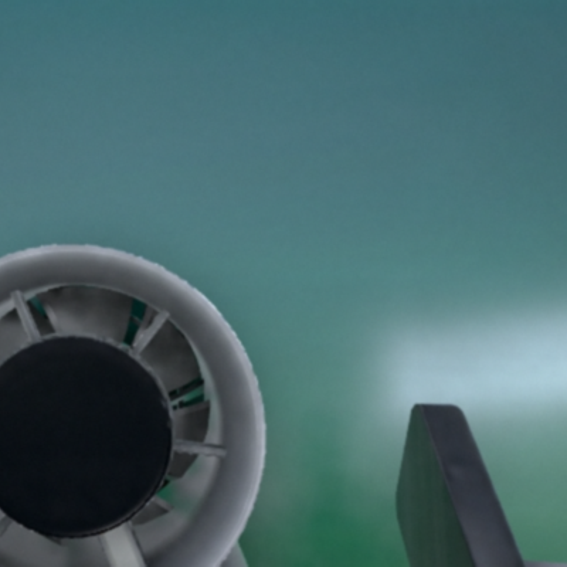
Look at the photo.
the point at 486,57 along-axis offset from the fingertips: 0.085 m.
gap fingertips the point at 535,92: 0.121 m.
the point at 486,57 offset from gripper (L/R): 0.079 m to the right.
